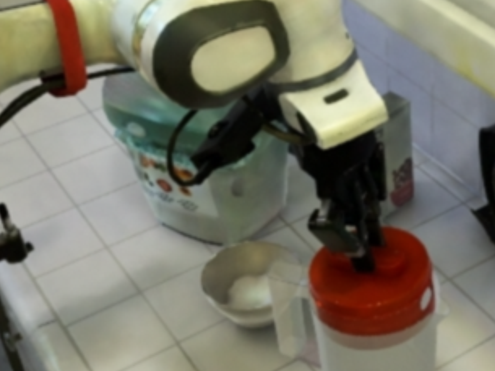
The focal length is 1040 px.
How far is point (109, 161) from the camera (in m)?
1.592
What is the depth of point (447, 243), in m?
1.404
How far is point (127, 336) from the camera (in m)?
1.289
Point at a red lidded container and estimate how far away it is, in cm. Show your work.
Location: (409, 266)
Endpoints: (315, 304), (431, 266)
Size in the image = √((431 − 315)² + (304 − 266)²) = 122 px
Actual size ≈ 11.9 cm
Distance = focal length × actual size ÷ size in the image = 1040 × 11.9 ÷ 122 = 101.4 cm
